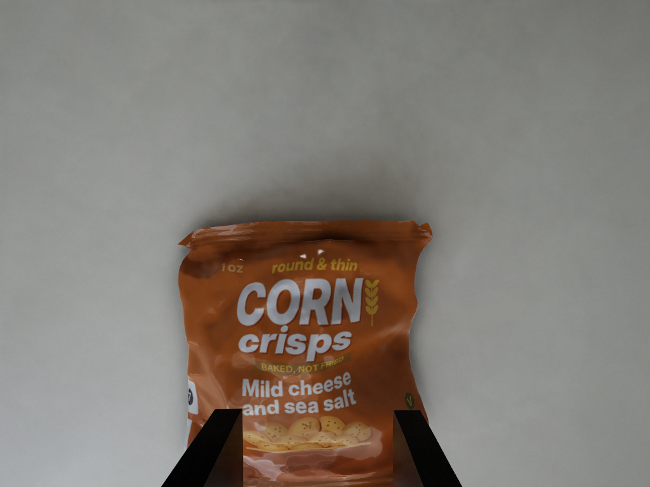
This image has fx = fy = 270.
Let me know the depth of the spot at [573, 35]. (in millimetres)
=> 167 millimetres.
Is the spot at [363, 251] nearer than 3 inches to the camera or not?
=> No.
